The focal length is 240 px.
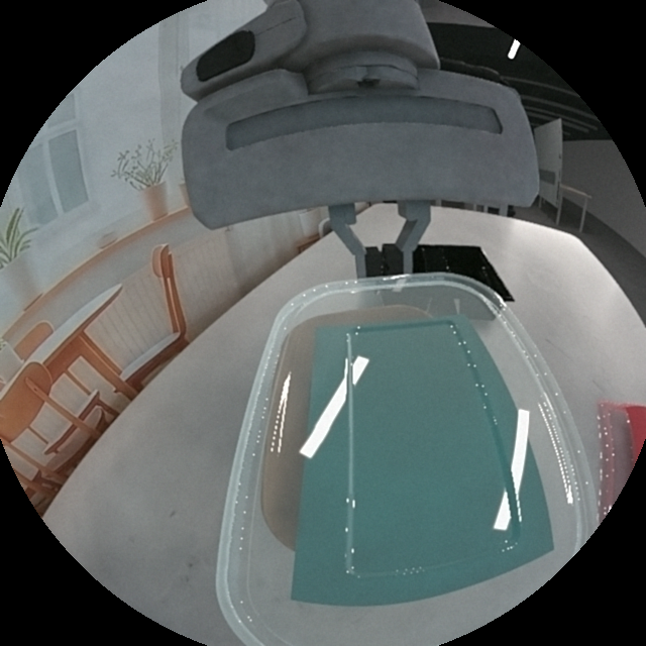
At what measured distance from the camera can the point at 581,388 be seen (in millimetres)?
125

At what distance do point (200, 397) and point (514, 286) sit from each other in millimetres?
432

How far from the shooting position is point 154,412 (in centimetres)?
20.4

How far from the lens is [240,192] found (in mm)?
100

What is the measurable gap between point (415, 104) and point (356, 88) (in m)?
0.03

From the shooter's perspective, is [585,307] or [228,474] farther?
[585,307]

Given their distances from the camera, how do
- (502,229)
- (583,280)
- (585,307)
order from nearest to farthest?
(585,307), (583,280), (502,229)

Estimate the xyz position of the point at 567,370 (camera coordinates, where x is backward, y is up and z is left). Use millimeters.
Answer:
(-145, -49, -252)

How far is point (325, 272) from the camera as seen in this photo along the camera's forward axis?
375 mm

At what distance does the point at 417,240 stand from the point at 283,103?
98 millimetres

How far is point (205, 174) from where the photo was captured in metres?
0.09

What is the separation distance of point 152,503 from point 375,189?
0.918 ft

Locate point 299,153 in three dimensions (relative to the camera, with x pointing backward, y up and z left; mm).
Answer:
(-89, 78, 11)

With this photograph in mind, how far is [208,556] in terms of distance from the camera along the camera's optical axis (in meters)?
0.09

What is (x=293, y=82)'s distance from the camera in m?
0.07

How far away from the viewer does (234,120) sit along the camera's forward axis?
0.08 metres

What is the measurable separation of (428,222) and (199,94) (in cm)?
13.6

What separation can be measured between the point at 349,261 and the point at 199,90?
34.5cm

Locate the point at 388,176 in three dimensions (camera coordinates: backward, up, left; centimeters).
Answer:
(-9.1, 6.8, -3.0)

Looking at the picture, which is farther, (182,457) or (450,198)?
(182,457)

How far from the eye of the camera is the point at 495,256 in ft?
1.10

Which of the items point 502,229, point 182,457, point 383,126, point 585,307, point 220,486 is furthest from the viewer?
point 502,229

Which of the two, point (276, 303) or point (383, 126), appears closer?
point (383, 126)
